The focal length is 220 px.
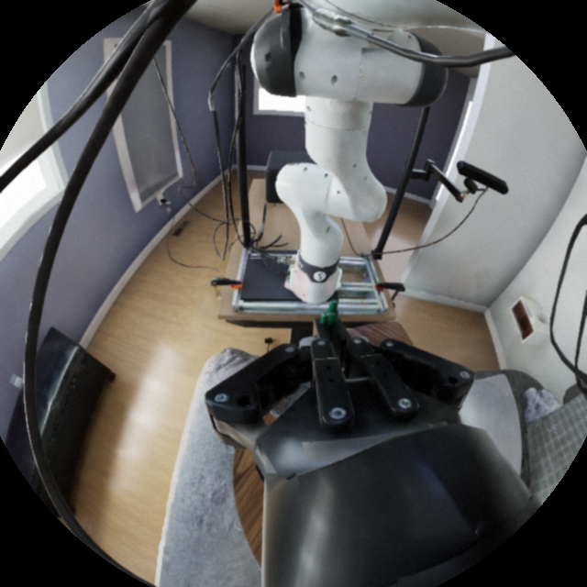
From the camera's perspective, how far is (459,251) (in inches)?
53.35

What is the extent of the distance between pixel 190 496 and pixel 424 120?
4.723 ft

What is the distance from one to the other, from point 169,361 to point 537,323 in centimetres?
254.9

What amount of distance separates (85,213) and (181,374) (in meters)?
1.355

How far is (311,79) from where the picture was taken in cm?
14.8

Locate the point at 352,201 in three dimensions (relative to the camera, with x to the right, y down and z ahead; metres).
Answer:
(0.117, -0.183, 0.410)

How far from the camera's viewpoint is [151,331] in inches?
55.27

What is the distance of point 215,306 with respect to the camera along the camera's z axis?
1.595 meters

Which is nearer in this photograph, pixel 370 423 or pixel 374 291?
pixel 370 423

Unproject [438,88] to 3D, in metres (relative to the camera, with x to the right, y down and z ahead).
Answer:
(0.150, -0.212, 0.126)

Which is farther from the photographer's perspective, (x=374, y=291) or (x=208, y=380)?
(x=208, y=380)

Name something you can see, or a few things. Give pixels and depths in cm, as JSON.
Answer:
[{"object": "pen", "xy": [331, 315], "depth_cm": 14.9}]

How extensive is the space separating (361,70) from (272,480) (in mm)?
281

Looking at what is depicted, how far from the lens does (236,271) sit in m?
0.810

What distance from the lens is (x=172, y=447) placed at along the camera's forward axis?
3.088 ft

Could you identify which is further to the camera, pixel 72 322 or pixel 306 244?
pixel 72 322

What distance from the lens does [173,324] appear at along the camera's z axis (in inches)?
57.68

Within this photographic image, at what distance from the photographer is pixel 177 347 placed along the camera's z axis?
135.6 cm
